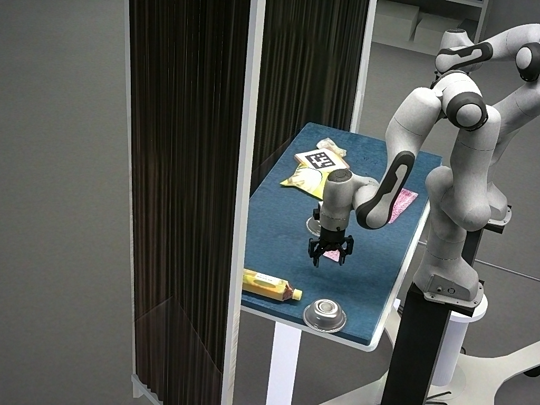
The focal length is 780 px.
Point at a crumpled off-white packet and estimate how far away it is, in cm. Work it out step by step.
Location: (319, 145)
Endpoints: (319, 141), (345, 152)
Apparent span = sqrt((345 - 319)^2 + (152 - 141)^2) = 28 px
Actual span ≈ 11.6 cm
Distance from the camera = focal length * actual span / apparent span = 780 * 11.6 / 28 = 323.1 cm
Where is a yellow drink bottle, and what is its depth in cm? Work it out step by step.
Location: (268, 283)
Endpoints: (264, 295), (270, 276)
Apparent span = sqrt((270 - 264)^2 + (295 - 276)^2) = 20 px
Actual span ≈ 6.2 cm
Distance from the camera = focal length * actual span / apparent span = 780 * 6.2 / 20 = 241.8 cm
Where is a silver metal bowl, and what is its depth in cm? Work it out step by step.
Location: (316, 312)
Endpoints: (313, 301), (335, 332)
Apparent span = sqrt((335 - 313)^2 + (332 - 301)^2) = 38 px
Actual span ≈ 11.3 cm
Distance from the camera = focal length * actual span / apparent span = 780 * 11.3 / 38 = 231.9 cm
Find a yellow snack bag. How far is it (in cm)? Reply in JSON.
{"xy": [311, 177], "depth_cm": 291.7}
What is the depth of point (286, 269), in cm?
254.0
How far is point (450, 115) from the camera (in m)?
2.082
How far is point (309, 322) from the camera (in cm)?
233.2
